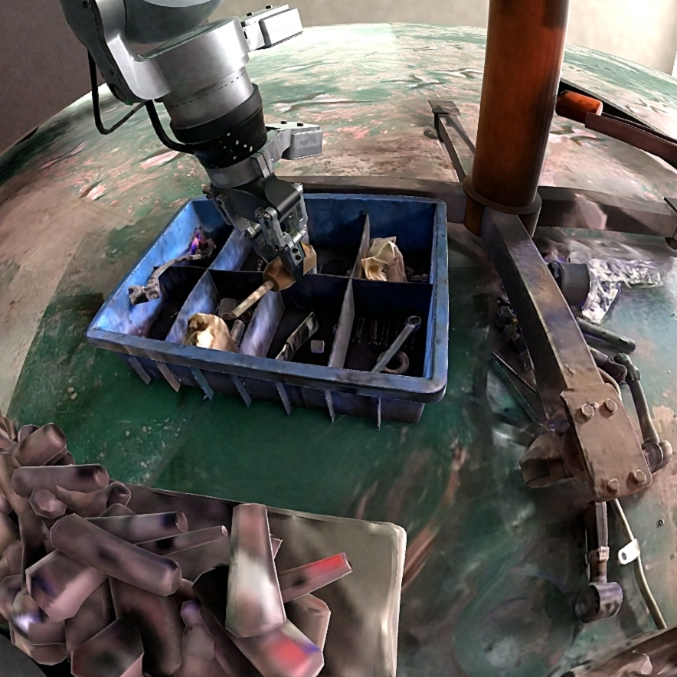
camera-to-dark grey tube at (596, 334) minus camera-to-grey metal crane leg at (590, 459) in centimeters?
Answer: 18.7 cm.
Is the crumpled beige paper at (386, 263) at a shallower depth than the grey hammer-shaped rod at (598, 598)? True or false?
Answer: False.
How far away does the amber screwdriver at (272, 275) sit from the point where this was shot in centimeters?
Answer: 35.6 cm.
How far from the camera would you say the surface at (188, 342) is in centimeters?
Answer: 44.1 cm.
At what distance from the camera does the surface at (562, 676) appear in centimeters?
Answer: 21.0 cm.
